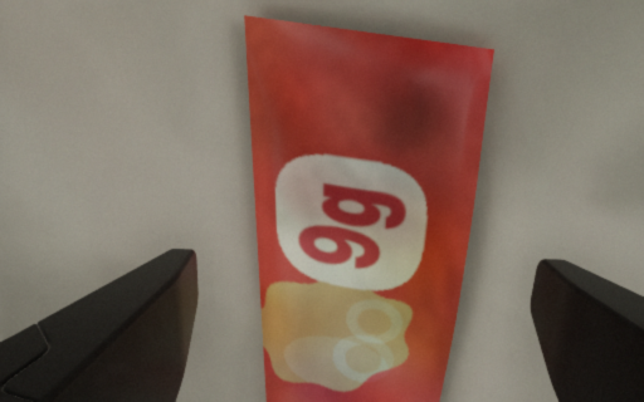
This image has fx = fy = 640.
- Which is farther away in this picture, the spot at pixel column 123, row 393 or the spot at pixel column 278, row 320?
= spot at pixel column 278, row 320
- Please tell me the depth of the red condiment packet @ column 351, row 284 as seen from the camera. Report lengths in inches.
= 4.9
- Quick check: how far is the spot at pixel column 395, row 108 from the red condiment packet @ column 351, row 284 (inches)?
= 1.4
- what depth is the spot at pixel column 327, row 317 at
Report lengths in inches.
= 5.0
